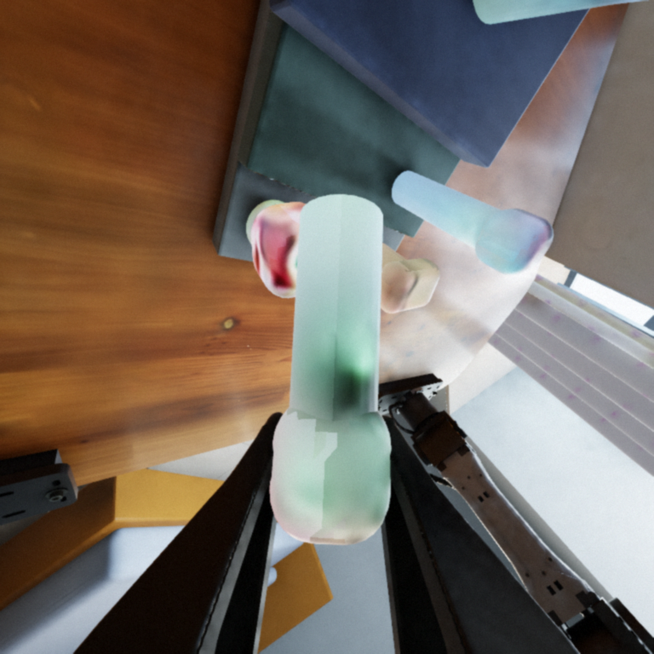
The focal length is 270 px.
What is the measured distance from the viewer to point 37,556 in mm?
1205

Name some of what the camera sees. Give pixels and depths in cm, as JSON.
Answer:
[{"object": "pale blue cylinder", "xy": [520, 248], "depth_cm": 13.3}, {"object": "pale mint cylinder", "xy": [332, 399], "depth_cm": 7.5}]

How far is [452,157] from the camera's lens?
212 millimetres

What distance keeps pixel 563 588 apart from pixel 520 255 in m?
0.410

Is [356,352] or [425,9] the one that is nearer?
[356,352]

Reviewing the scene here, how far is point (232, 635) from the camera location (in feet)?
0.225

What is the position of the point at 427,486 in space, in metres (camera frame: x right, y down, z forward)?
(0.024, 0.039, 0.066)

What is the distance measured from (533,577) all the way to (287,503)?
1.426ft

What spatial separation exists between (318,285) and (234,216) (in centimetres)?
14.2

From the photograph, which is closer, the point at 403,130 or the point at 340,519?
the point at 340,519

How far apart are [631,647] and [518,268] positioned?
1.323ft

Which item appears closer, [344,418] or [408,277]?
[344,418]

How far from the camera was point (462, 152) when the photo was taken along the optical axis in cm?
19.2

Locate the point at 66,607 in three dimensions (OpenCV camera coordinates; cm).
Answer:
(-103.0, 111.1, 108.0)

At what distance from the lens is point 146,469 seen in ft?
4.757

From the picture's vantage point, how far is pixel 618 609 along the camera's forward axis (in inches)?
11.05

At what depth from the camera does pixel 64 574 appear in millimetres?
1145

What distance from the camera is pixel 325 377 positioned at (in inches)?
2.99
